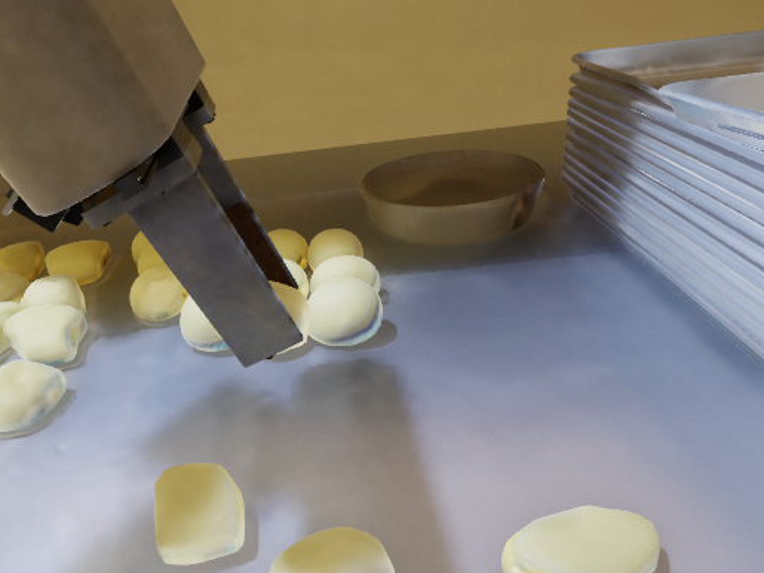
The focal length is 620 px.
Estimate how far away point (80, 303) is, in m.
0.43
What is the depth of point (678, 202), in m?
0.36
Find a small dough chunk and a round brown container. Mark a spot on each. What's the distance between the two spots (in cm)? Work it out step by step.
Small dough chunk: pixel (193, 523), depth ≈ 24.1 cm
Round brown container: pixel (395, 199), depth ≈ 52.9 cm
Difference across the image ≈ 22.1 cm
Depth difference = 52.9 - 24.1 = 28.8 cm
Straight-line distance = √(difference across the image² + depth difference²) = √(22.1² + 28.8²) = 36.3 cm
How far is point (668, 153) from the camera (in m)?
0.36
